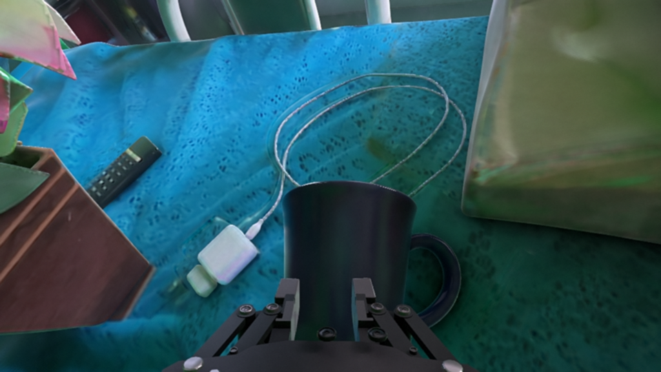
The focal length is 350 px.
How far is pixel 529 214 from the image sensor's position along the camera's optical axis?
0.825ft

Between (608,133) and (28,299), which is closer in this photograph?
(608,133)

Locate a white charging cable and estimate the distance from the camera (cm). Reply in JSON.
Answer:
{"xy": [255, 231], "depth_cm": 31.9}

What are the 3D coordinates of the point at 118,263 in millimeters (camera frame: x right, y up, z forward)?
(-185, -67, 308)

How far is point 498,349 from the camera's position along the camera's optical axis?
0.749 feet

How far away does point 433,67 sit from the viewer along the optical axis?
0.389m

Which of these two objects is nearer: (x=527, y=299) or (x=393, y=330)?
(x=393, y=330)

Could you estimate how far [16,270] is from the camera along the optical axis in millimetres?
227

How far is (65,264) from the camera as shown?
0.260 meters

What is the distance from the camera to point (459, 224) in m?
0.281

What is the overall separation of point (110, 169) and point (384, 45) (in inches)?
14.34

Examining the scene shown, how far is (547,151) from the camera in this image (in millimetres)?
202

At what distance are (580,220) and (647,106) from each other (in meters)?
0.086

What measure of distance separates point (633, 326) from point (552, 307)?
0.140 ft

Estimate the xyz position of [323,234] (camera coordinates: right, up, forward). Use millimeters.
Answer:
(-4, -29, 213)

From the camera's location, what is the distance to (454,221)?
28.4 centimetres

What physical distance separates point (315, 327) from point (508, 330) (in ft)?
0.432

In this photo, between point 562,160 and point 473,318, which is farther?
point 473,318

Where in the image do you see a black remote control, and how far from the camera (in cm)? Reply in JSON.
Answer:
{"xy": [139, 154], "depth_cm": 42.1}

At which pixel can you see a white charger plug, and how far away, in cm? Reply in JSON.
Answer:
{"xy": [227, 247], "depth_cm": 30.6}
